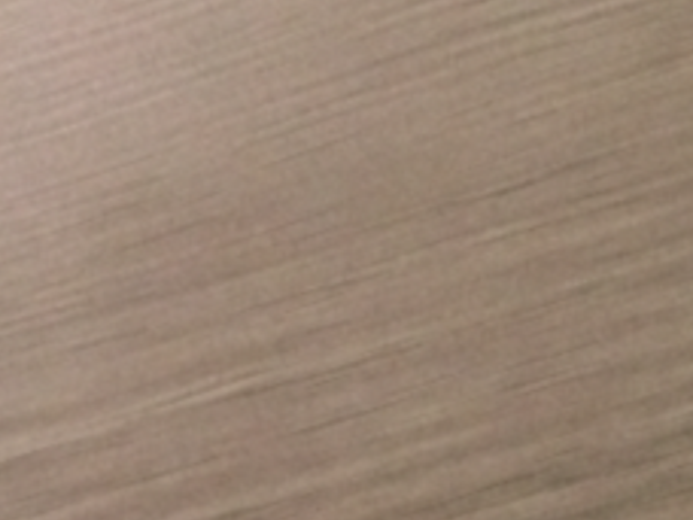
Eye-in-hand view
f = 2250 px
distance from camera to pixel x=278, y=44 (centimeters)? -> 17.9 cm
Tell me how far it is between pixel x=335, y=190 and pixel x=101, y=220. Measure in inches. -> 0.7 in
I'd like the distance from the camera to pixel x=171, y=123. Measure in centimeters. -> 17.9 cm
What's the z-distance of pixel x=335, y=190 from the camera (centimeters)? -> 18.1 cm
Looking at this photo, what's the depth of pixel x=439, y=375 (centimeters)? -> 18.5 cm
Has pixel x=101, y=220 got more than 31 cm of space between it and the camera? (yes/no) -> no
